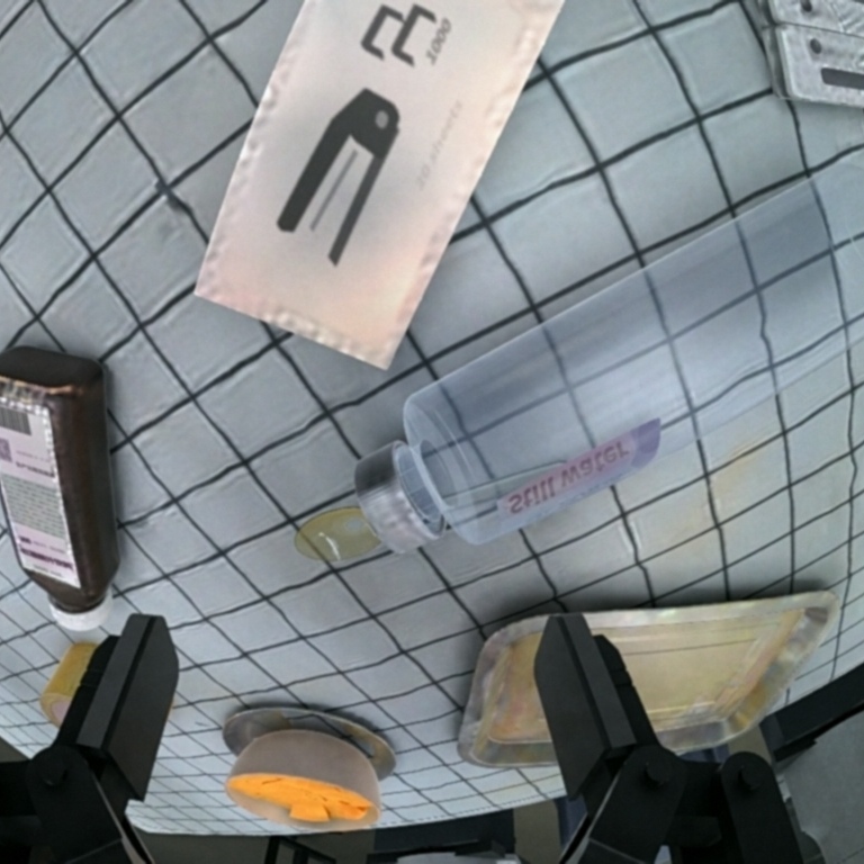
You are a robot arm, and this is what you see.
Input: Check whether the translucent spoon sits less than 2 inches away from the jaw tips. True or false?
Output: False.
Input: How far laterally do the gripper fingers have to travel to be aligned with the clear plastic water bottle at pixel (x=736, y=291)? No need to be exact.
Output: 5 inches to the right.
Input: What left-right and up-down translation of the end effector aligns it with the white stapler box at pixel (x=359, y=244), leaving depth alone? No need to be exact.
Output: 0 inches to the right, 3 inches up.
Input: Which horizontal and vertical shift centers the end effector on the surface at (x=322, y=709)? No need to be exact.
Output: 1 inch to the left, 9 inches down.
